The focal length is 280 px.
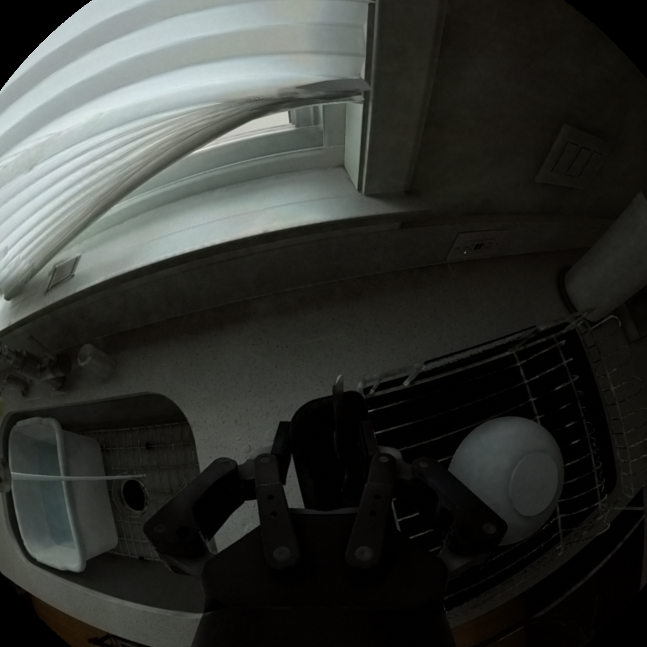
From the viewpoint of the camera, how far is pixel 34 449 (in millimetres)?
442

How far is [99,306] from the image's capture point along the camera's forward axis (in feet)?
1.201

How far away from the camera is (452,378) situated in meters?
0.342

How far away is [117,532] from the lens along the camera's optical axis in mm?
444

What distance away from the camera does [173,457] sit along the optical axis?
56.3 cm

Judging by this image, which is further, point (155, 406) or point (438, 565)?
point (155, 406)

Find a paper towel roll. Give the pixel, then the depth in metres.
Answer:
(610, 269), 0.311 metres

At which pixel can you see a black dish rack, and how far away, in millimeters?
(536, 363), 345 millimeters

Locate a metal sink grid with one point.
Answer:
[144, 558]

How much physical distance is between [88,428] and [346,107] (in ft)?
3.074

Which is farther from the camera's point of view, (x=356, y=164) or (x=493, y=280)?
(x=493, y=280)

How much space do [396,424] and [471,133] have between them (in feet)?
1.231

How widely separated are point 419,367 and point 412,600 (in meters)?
0.195

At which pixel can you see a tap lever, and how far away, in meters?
[61, 360], 0.354 meters

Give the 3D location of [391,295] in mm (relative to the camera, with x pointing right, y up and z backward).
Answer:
(112, 46, -454)

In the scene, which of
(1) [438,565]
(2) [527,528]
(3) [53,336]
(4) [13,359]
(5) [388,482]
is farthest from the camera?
(3) [53,336]

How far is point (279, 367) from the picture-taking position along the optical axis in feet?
1.342

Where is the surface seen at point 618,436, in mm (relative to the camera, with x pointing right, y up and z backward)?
(610, -227, -309)

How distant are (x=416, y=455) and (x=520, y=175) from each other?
17.35 inches

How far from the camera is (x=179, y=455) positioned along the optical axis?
566mm

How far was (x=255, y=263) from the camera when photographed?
1.272 feet
